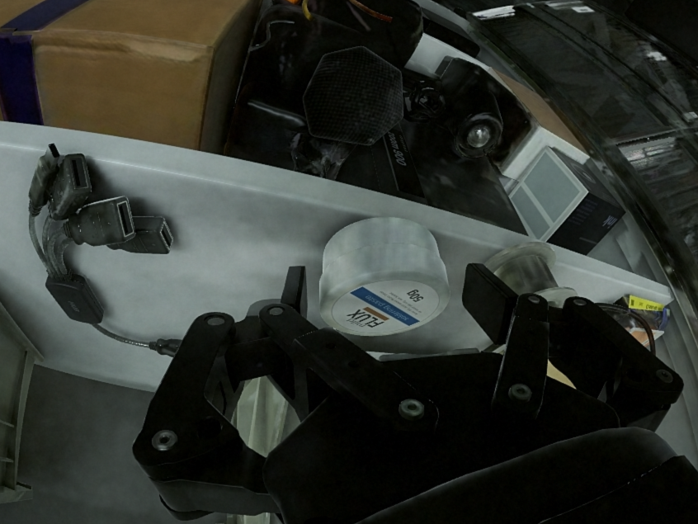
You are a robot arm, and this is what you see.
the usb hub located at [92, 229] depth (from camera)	116 mm.
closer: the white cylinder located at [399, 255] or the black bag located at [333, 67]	The white cylinder.
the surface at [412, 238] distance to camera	148 mm.
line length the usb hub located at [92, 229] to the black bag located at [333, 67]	266 mm.
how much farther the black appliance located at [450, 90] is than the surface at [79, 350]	146 mm.
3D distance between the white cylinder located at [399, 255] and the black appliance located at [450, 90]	381 mm.
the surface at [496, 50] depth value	671 mm.
